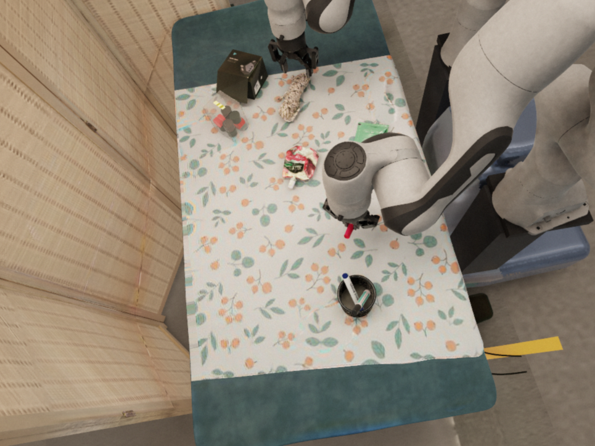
[request] I need the actual distance from the pouch near (306, 158) to the black cardboard box near (235, 80), not the on-screen one.
[reply] 333 millimeters
[request] Which is farther from the spot the photo was taken from, the spot at pixel (165, 291) or the pouch near (306, 158)?
[reply] the spot at pixel (165, 291)
[request] What distance is the clear plastic box near (236, 122) from the camera at?
[reply] 1189 millimeters
[request] Find the distance between the black cardboard box near (235, 80) and the camera.
[reply] 1210 millimeters
[request] How far is the spot at pixel (584, 173) away from the spot at pixel (428, 264)?
[reply] 413 millimeters
[request] Distance of the spot at pixel (428, 264) from camera < 700 millimeters?
[reply] no
[request] At what distance from the camera does the spot at pixel (584, 173) appear?
[reply] 699 millimeters
[request] Depth check: is the spot at pixel (72, 284) in front of the spot at pixel (370, 419) from the camera's point of view?
[reply] no
